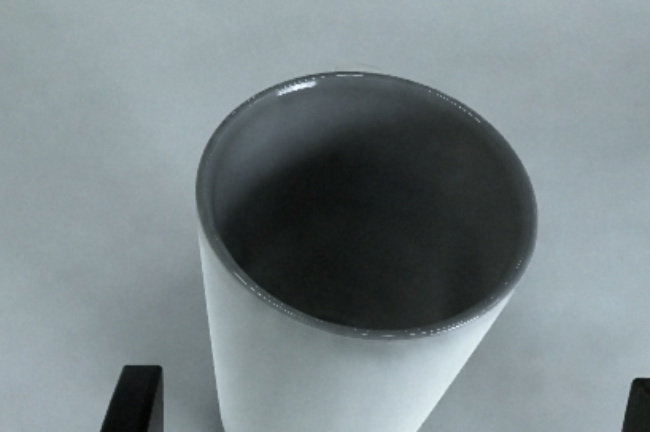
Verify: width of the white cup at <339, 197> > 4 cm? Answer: yes
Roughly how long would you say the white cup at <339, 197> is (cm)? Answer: Around 12.1 cm, longest side.
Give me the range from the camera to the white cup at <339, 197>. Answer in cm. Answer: The camera is 26.7 cm from the white cup at <339, 197>.
